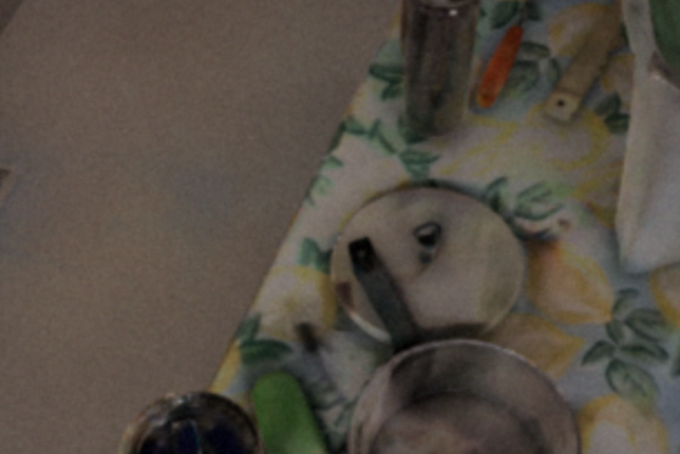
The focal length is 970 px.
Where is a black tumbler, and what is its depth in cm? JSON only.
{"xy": [189, 446], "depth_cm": 58.0}
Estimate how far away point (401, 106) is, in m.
0.903
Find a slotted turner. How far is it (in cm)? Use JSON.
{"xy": [502, 63], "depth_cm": 89.8}
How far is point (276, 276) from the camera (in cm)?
82.8
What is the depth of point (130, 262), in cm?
179.2
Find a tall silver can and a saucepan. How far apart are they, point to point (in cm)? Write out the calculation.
Tall silver can: pixel (452, 21), depth ≈ 75.5 cm
Saucepan: pixel (423, 446), depth ≈ 73.6 cm
Offset in the image plane ≈ 33.0 cm
Depth offset = 75.5 - 73.6 = 1.9 cm
Distance = sqrt(offset in the image plane^2 + depth offset^2) = sqrt(33.0^2 + 1.9^2) = 33.1 cm
